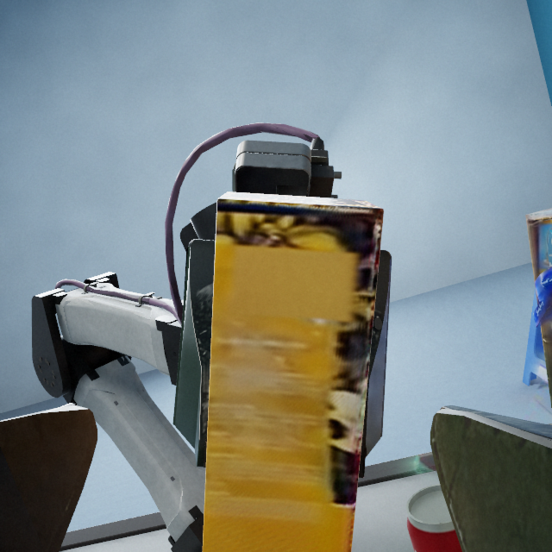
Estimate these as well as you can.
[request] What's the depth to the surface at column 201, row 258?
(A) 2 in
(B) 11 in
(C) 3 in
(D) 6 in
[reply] B
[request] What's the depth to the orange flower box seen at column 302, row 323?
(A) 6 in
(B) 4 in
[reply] A
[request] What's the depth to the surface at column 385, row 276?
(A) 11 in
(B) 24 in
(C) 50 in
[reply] A
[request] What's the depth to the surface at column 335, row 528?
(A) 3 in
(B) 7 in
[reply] B
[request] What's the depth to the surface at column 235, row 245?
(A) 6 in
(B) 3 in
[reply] A
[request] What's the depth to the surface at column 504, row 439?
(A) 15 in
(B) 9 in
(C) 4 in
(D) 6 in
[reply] C
